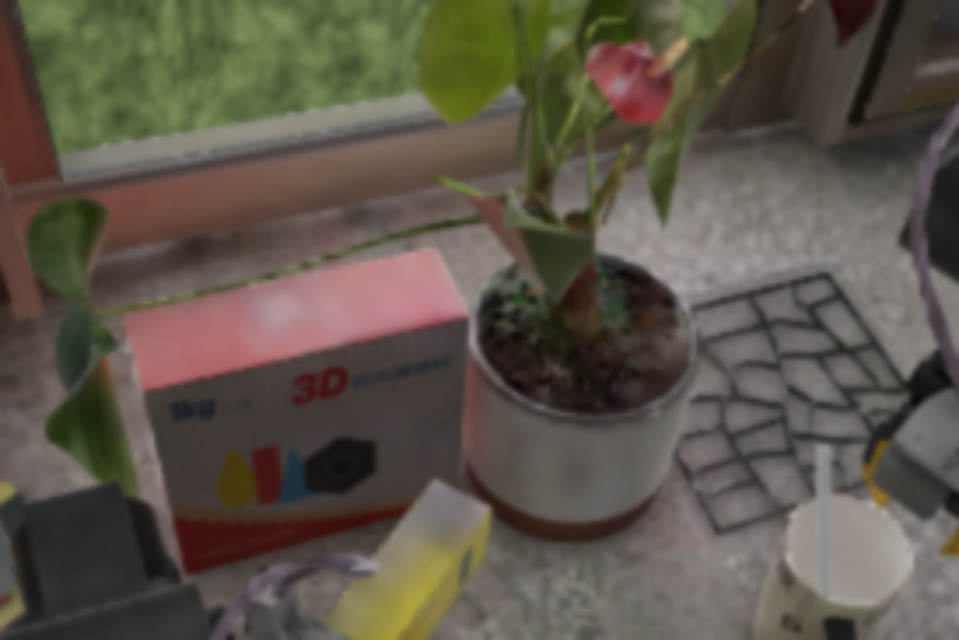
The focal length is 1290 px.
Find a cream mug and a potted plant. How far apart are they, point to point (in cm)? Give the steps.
Cream mug: pixel (866, 568), depth ≈ 94.0 cm
Potted plant: pixel (579, 354), depth ≈ 91.1 cm
Gap across the image ≈ 25.7 cm
Depth gap = 94.0 - 91.1 = 2.9 cm
Total distance = √(gap across the image² + depth gap²) = √(25.7² + 2.9²) = 25.9 cm
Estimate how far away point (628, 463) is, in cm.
92.6
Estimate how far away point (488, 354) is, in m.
0.91
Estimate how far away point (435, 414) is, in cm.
91.0
